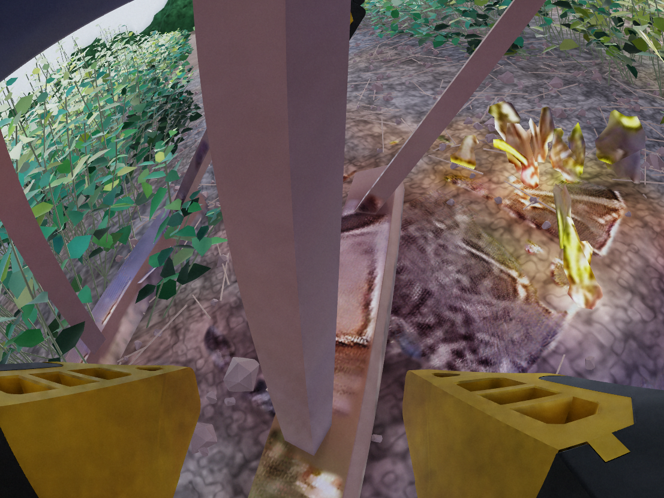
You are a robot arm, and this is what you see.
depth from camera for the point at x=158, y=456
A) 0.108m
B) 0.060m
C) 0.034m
B
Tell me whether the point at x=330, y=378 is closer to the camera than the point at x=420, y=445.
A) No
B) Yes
A
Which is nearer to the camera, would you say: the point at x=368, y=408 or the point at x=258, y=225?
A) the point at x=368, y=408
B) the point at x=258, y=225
B
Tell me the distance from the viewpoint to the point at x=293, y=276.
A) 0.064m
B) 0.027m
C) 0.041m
A
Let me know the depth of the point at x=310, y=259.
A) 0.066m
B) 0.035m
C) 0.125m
A
